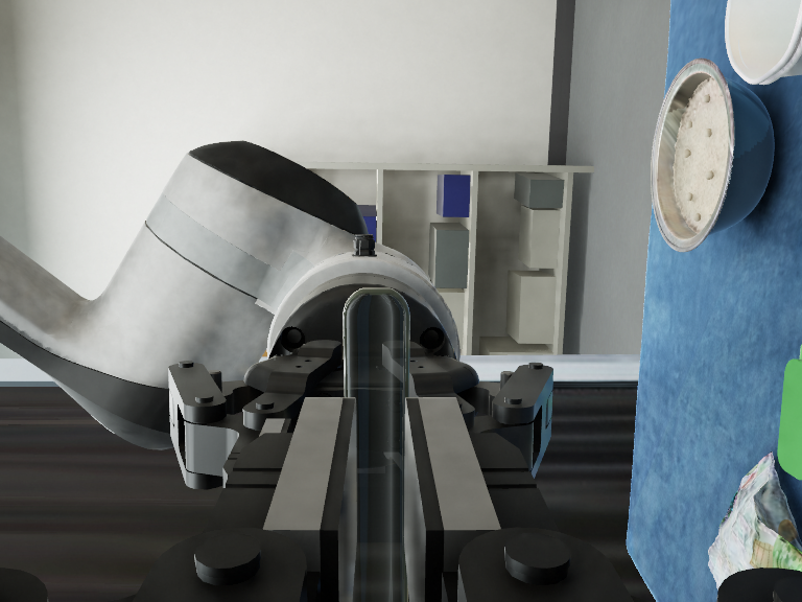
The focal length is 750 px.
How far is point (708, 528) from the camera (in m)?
0.585
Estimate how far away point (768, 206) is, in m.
0.504
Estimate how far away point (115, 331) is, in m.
0.391
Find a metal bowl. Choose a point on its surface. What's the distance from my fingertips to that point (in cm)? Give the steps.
Where the fingertips would meet: at (380, 488), depth ≈ 9.6 cm
Metal bowl: at (734, 162), depth ≈ 47.5 cm
Forward = object depth − fingertip depth = 47.5 − 9.6 = 37.9 cm
Right of the fingertips ≈ 22.7 cm
Down from the fingertips ≈ -11.2 cm
Distance = √(forward² + right² + down²) = √(37.9² + 22.7² + (-11.2)²) = 45.6 cm
